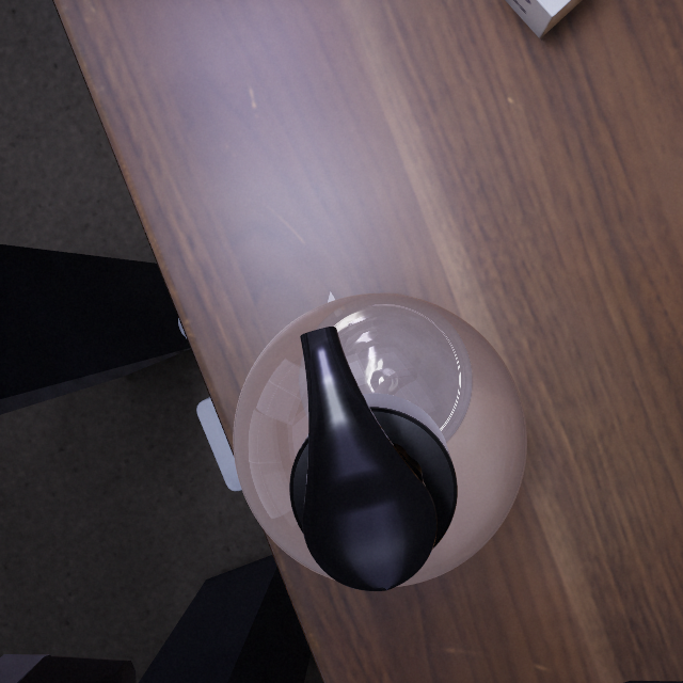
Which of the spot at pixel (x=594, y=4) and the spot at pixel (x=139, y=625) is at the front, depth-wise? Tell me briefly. Looks like the spot at pixel (x=594, y=4).
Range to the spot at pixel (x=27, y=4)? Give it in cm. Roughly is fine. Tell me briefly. 118 centimetres, roughly.
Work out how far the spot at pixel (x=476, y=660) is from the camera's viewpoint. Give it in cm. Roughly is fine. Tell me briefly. About 31 centimetres from the camera.
